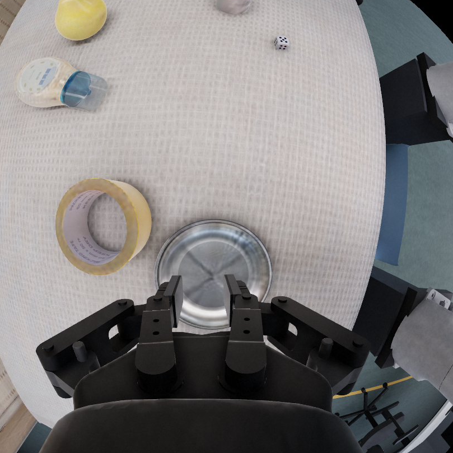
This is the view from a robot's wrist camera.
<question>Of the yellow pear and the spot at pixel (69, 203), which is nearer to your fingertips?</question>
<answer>spot at pixel (69, 203)</answer>
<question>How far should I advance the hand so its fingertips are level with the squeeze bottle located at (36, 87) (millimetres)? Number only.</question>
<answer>65</answer>
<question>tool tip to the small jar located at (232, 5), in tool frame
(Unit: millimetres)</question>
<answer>right: 39, up: 342, forward: 88</answer>
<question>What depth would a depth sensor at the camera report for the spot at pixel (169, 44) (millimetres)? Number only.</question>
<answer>199</answer>
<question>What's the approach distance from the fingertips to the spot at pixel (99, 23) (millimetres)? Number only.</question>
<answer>81</answer>
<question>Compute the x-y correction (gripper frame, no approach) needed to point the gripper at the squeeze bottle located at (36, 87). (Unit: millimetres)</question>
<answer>left: 211, up: 223</answer>
